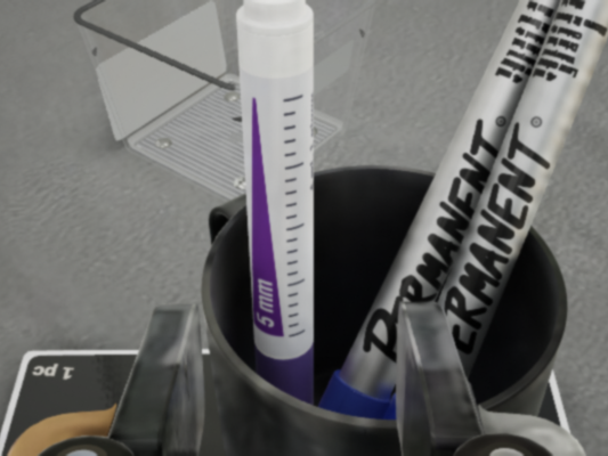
(1) From where the camera stands, is the point at (396, 110) or the silver marker at (486, 259) closer? Tell me briefly.
Solution: The silver marker at (486, 259) is closest.
(2) in the picture how much farther away the point at (45, 128) is than the purple marker at (274, 178)
In centimetres, please. Tell me briefly.
Solution: Approximately 27 centimetres.
(3) distance the purple marker at (274, 178) and the silver marker at (486, 259)
In centimetres, please. Tell me briefly.
Solution: My estimate is 5 centimetres.
(4) What distance is the point at (266, 286) from the camera at (centimetres)? Tell me briefly.
Solution: The depth is 21 centimetres.
(5) is the point at (106, 173) further away than 89 centimetres from cam
Solution: No.
(6) Camera-wise, the point at (334, 164) or the point at (424, 353), which is closer? Tell me briefly.
Solution: Closer: the point at (424, 353)
(7) Give me the range from the camera to the point at (438, 246). In centimetres, please. Tell me briefly.
Solution: About 21 centimetres.
